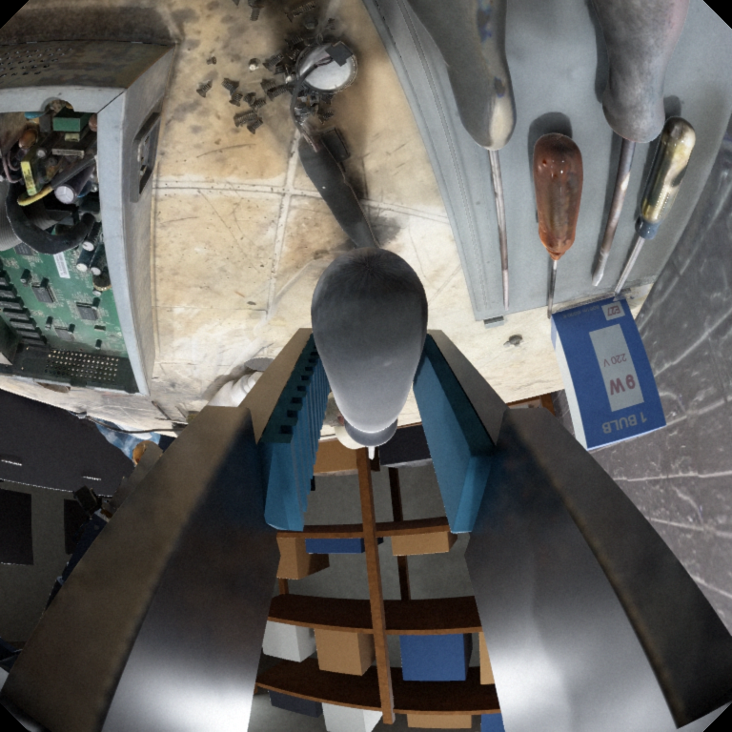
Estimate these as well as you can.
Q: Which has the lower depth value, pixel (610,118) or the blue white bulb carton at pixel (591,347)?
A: pixel (610,118)
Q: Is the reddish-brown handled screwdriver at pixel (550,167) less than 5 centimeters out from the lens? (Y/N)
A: N
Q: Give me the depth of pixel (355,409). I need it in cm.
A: 8.6
